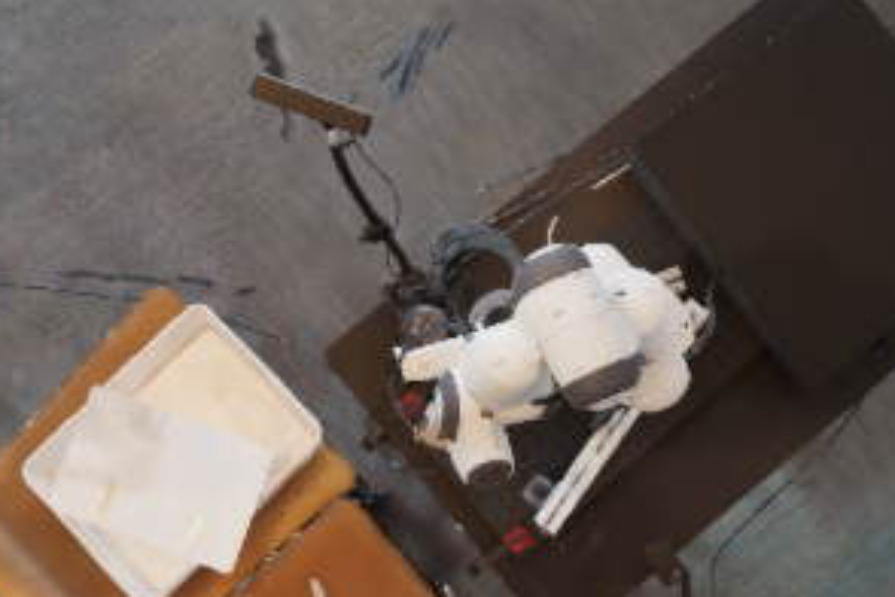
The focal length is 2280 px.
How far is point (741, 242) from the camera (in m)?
3.557
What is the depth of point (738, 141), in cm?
358.8
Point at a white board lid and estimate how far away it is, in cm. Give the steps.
Position in the image: (193, 470)
Edge pixels: (70, 445), (252, 511)
Size in the image = √((252 - 70)² + (511 - 445)²) = 194 px
True size ≈ 29.5 cm
Distance = focal length · true size / size in the image = 2280 · 29.5 / 194 = 346.7 cm
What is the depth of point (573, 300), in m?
2.897
